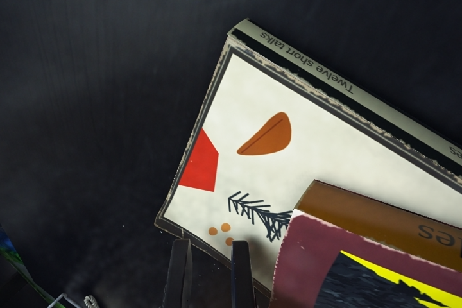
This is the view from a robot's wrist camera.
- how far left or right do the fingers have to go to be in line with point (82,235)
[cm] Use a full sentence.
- Taken left-right from the claw, point (82,235) is located 13.9 cm to the left.
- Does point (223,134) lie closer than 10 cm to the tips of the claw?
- Yes
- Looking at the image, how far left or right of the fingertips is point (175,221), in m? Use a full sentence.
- For the fingers to line up with point (175,221), the hand should shift 0.020 m to the left.
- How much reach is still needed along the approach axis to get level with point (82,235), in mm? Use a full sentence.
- The remaining forward travel before the fingers are even with point (82,235) is 105 mm.
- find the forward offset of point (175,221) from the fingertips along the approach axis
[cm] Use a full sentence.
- Moving straight along its axis, the tool tip reaches the level of point (175,221) after 2.2 cm.
